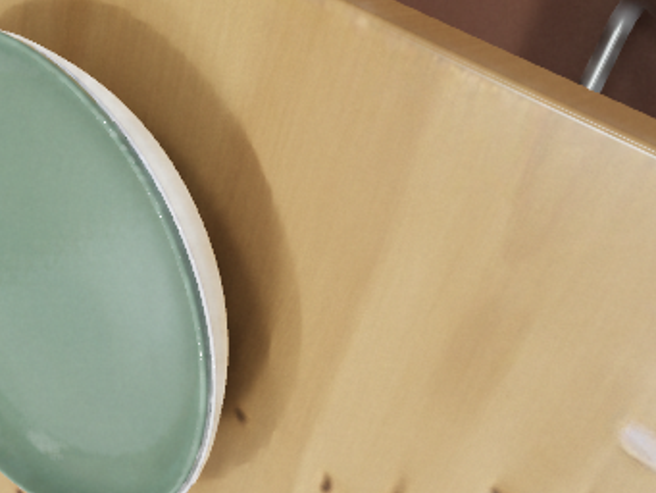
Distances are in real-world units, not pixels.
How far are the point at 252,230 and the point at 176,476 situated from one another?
0.083m

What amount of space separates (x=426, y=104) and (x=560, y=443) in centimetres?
9.1

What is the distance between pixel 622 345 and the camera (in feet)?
0.687

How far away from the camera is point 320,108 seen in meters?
0.235

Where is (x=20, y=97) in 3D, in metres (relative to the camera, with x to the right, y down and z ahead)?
(-0.099, -0.048, 0.270)

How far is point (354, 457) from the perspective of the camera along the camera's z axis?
0.884 ft

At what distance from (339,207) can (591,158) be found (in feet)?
0.228

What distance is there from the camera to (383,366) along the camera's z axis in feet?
0.825

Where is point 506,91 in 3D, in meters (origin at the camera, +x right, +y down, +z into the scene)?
(0.040, -0.036, 0.204)

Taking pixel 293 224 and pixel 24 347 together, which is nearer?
pixel 293 224

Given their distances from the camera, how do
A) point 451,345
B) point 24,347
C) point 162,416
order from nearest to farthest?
point 451,345
point 162,416
point 24,347

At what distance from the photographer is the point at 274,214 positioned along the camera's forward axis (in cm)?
25.6

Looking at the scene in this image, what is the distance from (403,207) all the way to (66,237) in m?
0.119

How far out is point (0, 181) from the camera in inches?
11.50

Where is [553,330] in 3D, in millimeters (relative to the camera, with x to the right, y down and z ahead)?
(54, 20, 218)

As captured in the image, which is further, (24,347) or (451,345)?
(24,347)

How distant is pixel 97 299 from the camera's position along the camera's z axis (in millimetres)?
284

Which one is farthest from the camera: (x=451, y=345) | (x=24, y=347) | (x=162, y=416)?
(x=24, y=347)

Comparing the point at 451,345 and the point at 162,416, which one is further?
the point at 162,416

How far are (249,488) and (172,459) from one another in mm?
35

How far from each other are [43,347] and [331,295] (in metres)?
0.124

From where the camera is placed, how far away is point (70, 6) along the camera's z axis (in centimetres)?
27.8

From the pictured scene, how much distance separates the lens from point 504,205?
214 millimetres
